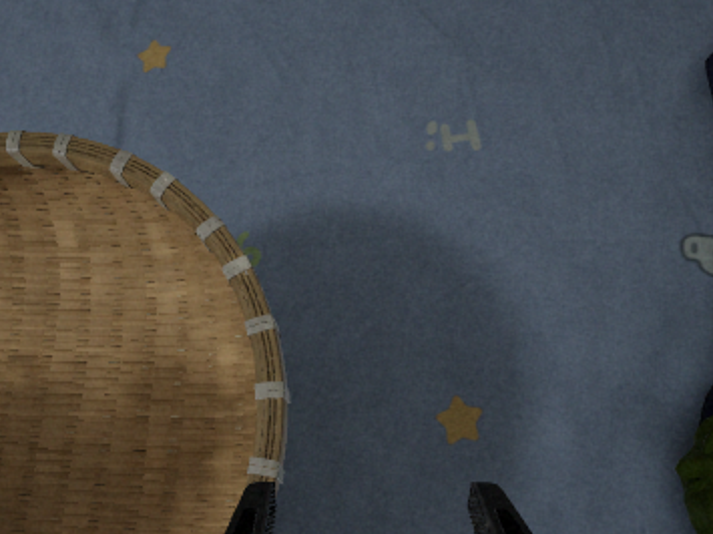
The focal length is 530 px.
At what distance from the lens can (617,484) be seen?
0.373m

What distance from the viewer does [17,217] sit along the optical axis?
30.3 centimetres

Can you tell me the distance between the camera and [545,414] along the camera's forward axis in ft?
1.298

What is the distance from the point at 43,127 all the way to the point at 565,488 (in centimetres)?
57.6

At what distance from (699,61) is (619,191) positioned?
5.47 inches

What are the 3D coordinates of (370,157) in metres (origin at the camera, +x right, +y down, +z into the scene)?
(0.011, -0.093, 0.488)

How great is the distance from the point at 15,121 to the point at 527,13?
19.95 inches

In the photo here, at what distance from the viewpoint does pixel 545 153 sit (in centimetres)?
47.2

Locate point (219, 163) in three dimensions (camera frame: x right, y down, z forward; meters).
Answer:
(-0.128, -0.092, 0.502)

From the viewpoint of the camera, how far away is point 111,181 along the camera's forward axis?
0.285 meters

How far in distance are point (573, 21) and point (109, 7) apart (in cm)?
45.9

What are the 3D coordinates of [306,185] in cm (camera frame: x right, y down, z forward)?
(-4.6, -6.9, 48.5)

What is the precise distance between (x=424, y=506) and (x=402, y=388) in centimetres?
9.0

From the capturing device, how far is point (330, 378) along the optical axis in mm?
421

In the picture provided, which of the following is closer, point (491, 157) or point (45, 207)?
point (45, 207)

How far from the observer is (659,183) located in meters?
0.453

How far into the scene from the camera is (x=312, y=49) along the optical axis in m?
0.536

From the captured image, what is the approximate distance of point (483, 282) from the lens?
0.437m

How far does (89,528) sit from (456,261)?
323 mm
